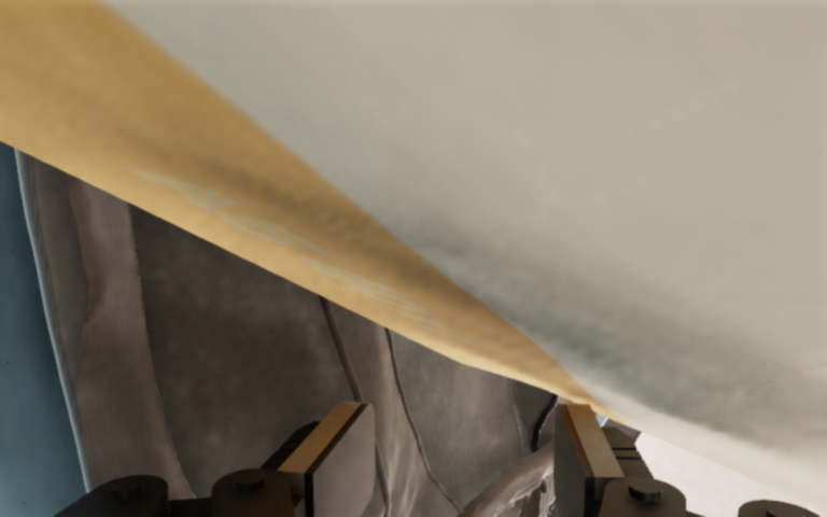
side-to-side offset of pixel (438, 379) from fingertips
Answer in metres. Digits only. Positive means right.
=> -0.009
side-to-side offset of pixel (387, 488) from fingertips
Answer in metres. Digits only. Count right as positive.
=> -0.019
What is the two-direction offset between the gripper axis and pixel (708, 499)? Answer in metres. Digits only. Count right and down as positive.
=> 0.155, 0.158
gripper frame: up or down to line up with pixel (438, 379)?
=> down
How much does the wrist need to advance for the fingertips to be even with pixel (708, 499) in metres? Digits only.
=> 0.287
